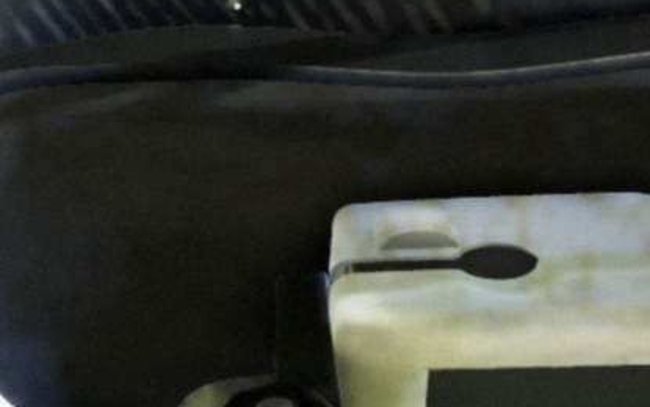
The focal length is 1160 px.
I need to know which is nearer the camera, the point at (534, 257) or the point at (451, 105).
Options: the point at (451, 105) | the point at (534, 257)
the point at (534, 257)
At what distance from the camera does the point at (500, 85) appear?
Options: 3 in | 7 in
7 in
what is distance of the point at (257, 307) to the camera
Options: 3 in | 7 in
7 in
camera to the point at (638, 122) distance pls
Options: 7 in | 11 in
7 in
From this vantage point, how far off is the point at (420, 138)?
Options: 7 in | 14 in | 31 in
7 in
